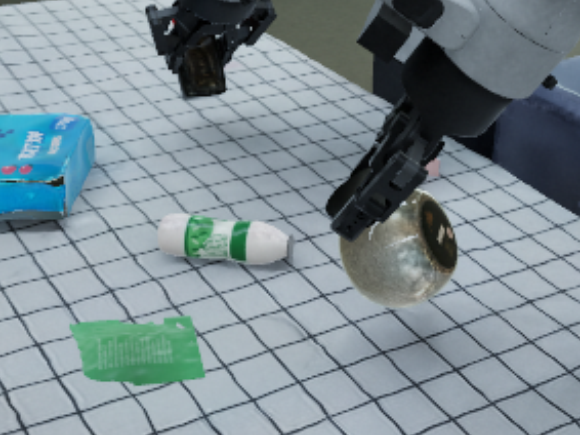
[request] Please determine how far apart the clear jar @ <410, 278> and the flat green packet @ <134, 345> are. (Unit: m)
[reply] 0.23 metres
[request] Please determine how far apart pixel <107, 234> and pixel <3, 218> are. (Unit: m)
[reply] 0.10 metres
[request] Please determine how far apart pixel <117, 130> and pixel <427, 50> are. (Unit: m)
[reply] 0.59 metres
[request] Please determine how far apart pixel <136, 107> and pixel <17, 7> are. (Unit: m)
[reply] 0.42 metres
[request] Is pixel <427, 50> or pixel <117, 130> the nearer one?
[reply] pixel <427, 50>
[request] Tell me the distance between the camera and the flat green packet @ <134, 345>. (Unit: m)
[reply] 0.85 metres
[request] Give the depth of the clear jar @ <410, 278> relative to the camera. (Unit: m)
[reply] 0.79 metres
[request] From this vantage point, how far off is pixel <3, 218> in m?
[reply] 1.03 metres
